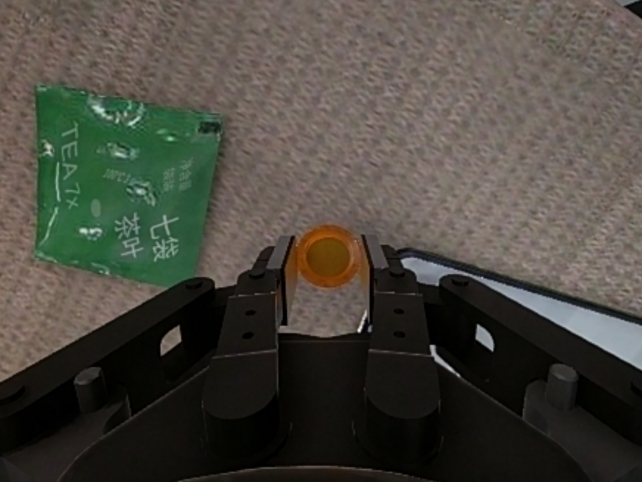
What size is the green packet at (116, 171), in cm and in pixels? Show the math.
True size ≈ 9.8 cm
Opposite edges: (99, 274), (129, 100)
Size in the image = √((129 − 99)² + (274 − 100)²) = 177 px
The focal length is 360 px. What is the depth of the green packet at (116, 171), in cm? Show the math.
Depth = focal length × true size / size in the image = 360 × 9.8 / 177 = 19.9 cm
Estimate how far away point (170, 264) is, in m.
0.200
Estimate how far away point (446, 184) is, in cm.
19.1
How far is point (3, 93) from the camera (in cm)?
18.3
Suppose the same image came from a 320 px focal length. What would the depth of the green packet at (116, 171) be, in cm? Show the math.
Depth = focal length × true size / size in the image = 320 × 9.8 / 177 = 17.7 cm
